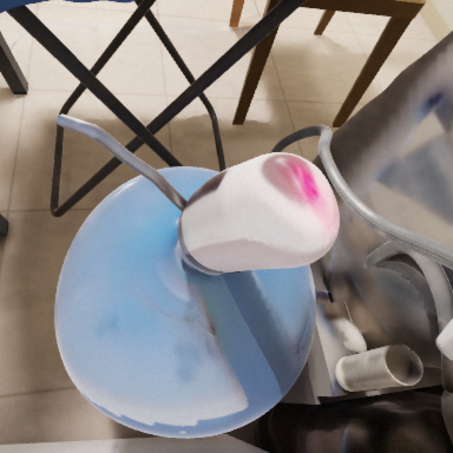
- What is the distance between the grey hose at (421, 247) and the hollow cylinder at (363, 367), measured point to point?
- 17.3 cm
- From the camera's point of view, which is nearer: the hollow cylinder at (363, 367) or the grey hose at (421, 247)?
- the grey hose
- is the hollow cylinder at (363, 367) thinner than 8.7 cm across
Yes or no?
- yes
